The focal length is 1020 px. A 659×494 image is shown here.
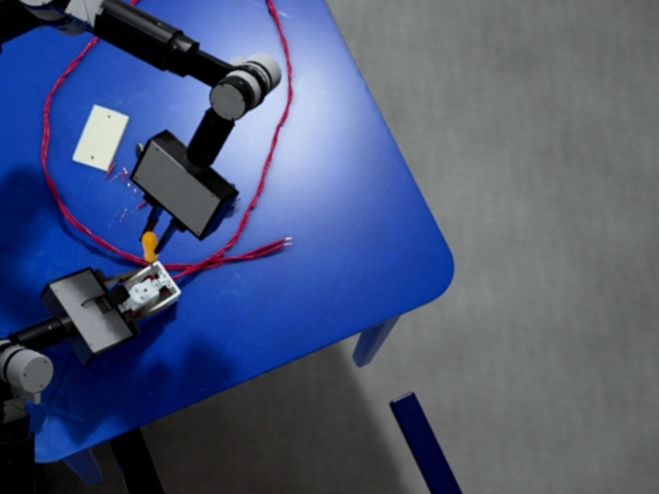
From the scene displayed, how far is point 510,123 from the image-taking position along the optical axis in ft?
9.156

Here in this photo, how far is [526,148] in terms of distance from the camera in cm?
277.2

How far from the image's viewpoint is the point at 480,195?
2712 mm

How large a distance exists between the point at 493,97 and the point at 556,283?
1.791 ft

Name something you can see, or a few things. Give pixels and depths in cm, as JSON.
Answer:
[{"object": "red twisted wires", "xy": [232, 241], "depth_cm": 180.0}, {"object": "white socket", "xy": [143, 298], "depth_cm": 169.8}, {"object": "cream cover plate", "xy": [94, 144], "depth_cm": 182.9}]

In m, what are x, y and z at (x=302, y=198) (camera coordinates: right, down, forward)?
(-0.049, -0.086, 1.844)

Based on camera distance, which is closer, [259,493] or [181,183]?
[181,183]

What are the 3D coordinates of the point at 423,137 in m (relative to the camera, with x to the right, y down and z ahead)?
(0.252, -0.292, 2.747)

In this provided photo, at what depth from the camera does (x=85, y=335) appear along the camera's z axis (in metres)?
1.583

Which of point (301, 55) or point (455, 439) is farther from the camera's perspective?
point (455, 439)

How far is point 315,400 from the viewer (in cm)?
248.7

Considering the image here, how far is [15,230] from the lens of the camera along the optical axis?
1.766 metres

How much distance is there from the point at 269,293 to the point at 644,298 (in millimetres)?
1285

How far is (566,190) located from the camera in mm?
2744

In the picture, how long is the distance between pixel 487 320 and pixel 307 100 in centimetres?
94.3

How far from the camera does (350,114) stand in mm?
1909

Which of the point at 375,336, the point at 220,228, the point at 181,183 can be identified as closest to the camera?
the point at 181,183

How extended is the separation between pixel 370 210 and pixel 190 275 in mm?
343
